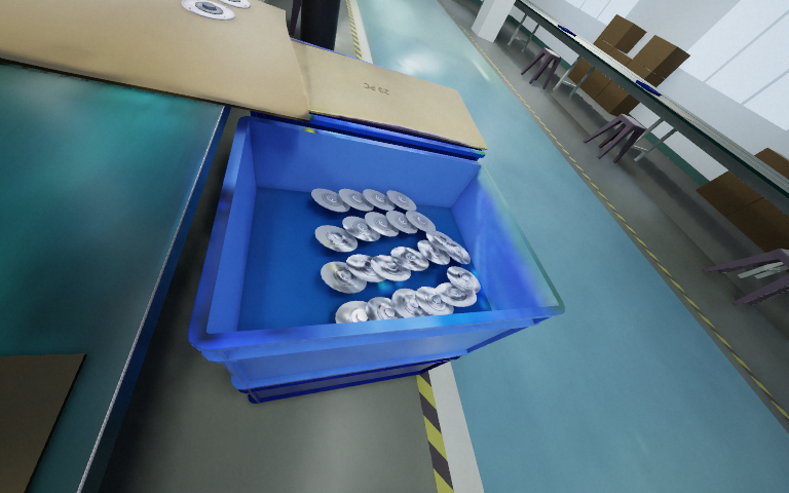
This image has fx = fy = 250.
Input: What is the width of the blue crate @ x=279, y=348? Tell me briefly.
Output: The blue crate @ x=279, y=348 has a width of 0.586 m.
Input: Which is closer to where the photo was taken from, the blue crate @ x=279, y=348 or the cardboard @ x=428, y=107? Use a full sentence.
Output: Depth-wise, of the blue crate @ x=279, y=348 and the cardboard @ x=428, y=107, the nearer is the blue crate.
